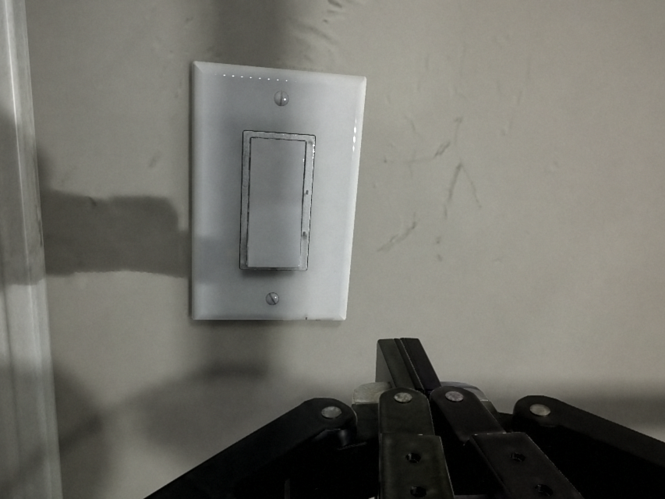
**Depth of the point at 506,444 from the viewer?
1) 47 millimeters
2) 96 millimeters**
2

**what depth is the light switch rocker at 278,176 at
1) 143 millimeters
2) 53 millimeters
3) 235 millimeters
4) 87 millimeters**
3

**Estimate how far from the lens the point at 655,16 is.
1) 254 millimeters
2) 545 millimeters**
1

